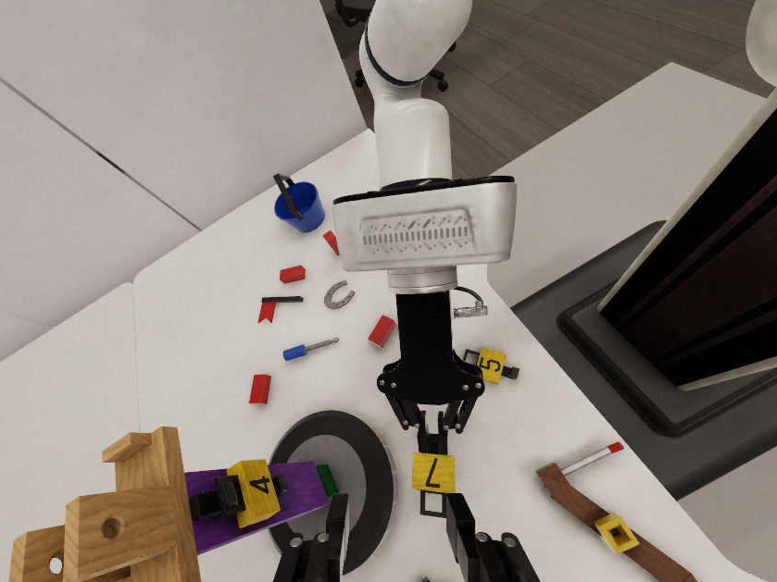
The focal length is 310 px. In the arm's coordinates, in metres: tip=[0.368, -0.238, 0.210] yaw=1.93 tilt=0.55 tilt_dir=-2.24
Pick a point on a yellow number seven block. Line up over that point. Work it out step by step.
Yellow number seven block: pixel (431, 468)
Spot straight below the gripper: (437, 484)
Offset right in the image ≈ -0.005 m
Offset up in the image ≈ 0.012 m
Image right, in the arm's axes = (cos(yaw), sin(yaw)) = (cos(1.93), sin(1.93)) = (-0.352, 0.936)
Image up, in the arm's axes = (-sin(yaw), cos(yaw)) = (-0.936, -0.352)
Move = offset right · image right + offset up · image up = -0.005 · (-0.352, 0.936) + 0.012 · (-0.936, -0.352) = (-0.009, -0.009) m
Goal = tip + move = (0.368, -0.238) + (-0.009, -0.009) = (0.359, -0.247) m
Length of the move = √((-0.009)² + (-0.009)²) = 0.013 m
Lined up before moving (within 0.02 m)? 0.013 < 0.02, so yes
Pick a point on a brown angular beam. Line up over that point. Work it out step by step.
Brown angular beam: pixel (654, 559)
Spot straight below the gripper: (437, 484)
Offset right in the image ≈ 0.162 m
Offset up in the image ≈ -0.054 m
Image right, in the arm's axes = (cos(yaw), sin(yaw)) = (cos(1.93), sin(1.93)) = (-0.352, 0.936)
Image up, in the arm's axes = (-sin(yaw), cos(yaw)) = (-0.936, -0.352)
Move = offset right · image right + offset up · image up = 0.162 · (-0.352, 0.936) + (-0.054) · (-0.936, -0.352) = (-0.006, 0.171) m
Goal = tip + move = (0.368, -0.238) + (-0.006, 0.171) = (0.362, -0.067) m
Length of the move = √((-0.006)² + 0.171²) = 0.171 m
Lined up before moving (within 0.02 m)? 0.171 ≥ 0.02, so no
